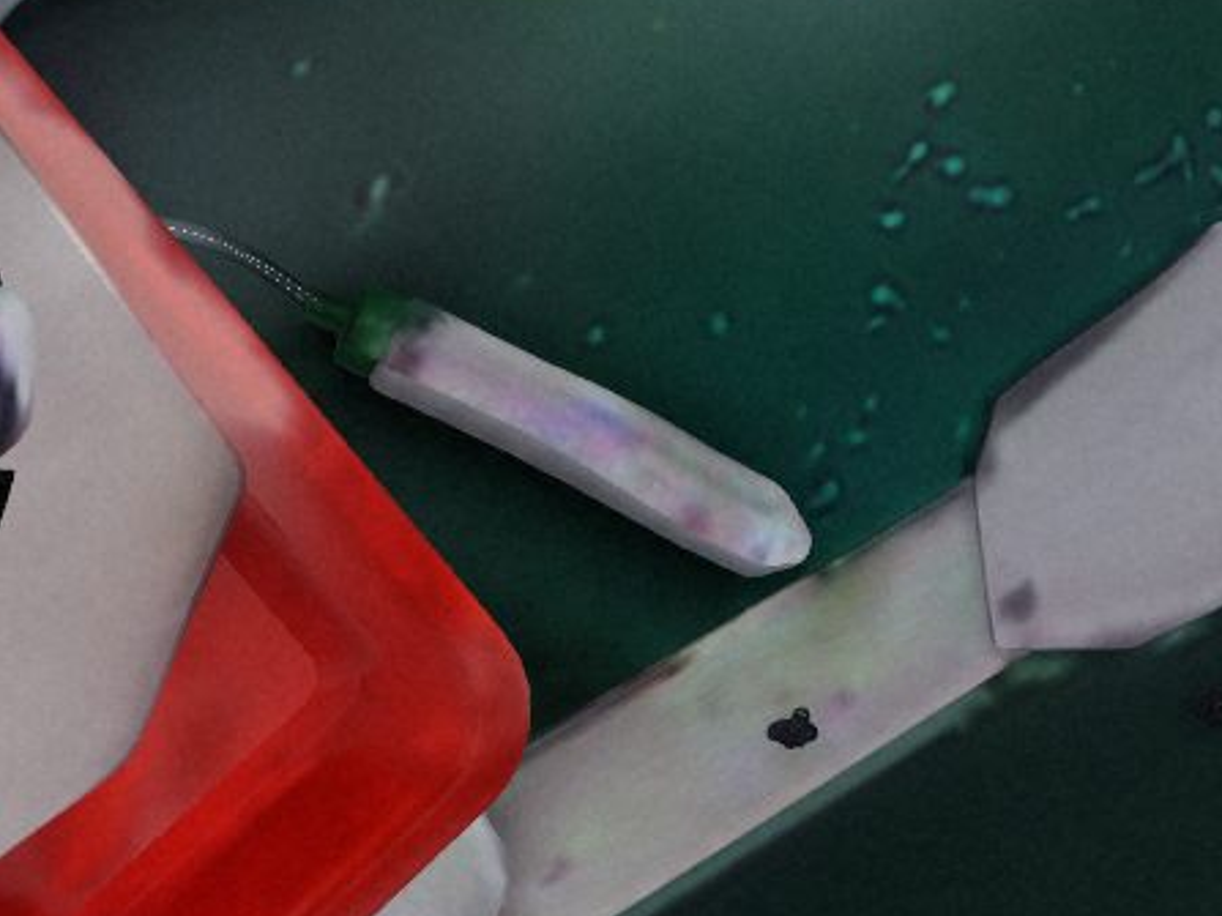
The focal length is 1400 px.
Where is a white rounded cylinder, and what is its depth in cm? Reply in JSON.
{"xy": [676, 507], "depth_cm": 33.5}
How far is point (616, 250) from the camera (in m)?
0.35
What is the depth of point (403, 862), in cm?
25.1
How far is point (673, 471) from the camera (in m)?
0.34
